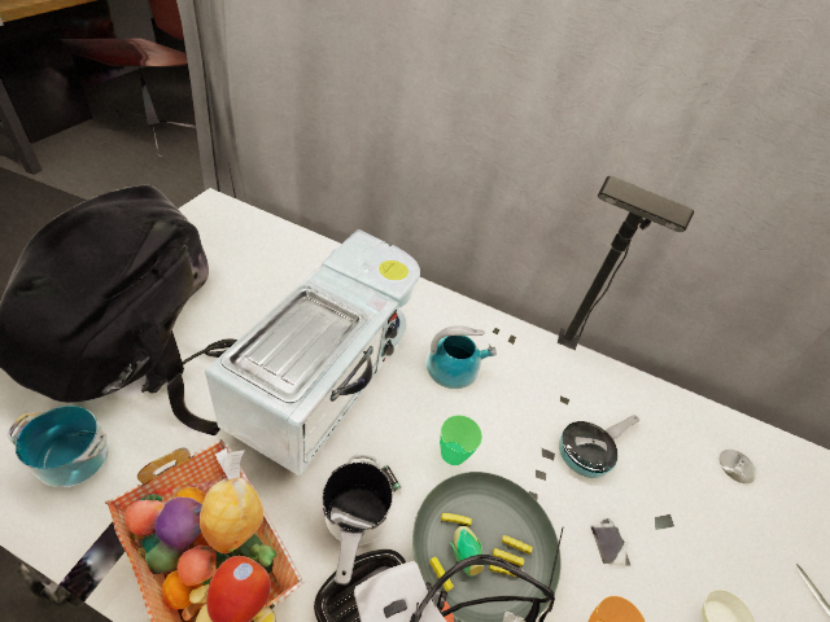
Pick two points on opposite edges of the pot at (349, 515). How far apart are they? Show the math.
Actual span ≈ 9.7 cm
Edge pixels: (327, 522), (388, 515)
Span in the image = √((388 − 327)² + (522 − 515)²) = 61 px
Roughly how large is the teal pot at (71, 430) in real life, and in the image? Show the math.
Actual span ≈ 13.5 cm
Edge pixels: (40, 412), (84, 480)
Span in the image = √((84 − 40)² + (480 − 412)²) = 81 px
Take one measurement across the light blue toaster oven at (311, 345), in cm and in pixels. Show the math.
Actual span ≈ 47.2 cm
Edge pixels: (240, 439), (388, 245)
Span in the image = √((388 − 240)² + (439 − 245)²) = 244 px
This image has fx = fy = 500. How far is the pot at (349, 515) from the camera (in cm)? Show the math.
Distance = focal length × actual span / span in the image = 500 × 9.7 / 61 = 79.5 cm
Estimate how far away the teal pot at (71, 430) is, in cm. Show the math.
Distance = focal length × actual span / span in the image = 500 × 13.5 / 81 = 83.3 cm
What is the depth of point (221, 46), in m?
1.457
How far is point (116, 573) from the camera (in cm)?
75.3
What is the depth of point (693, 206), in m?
1.305
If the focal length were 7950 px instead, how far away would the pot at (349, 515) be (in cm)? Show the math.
Distance = focal length × actual span / span in the image = 7950 × 9.7 / 61 = 1264.2 cm
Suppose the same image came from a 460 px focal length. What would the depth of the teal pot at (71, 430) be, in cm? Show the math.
Distance = focal length × actual span / span in the image = 460 × 13.5 / 81 = 76.7 cm
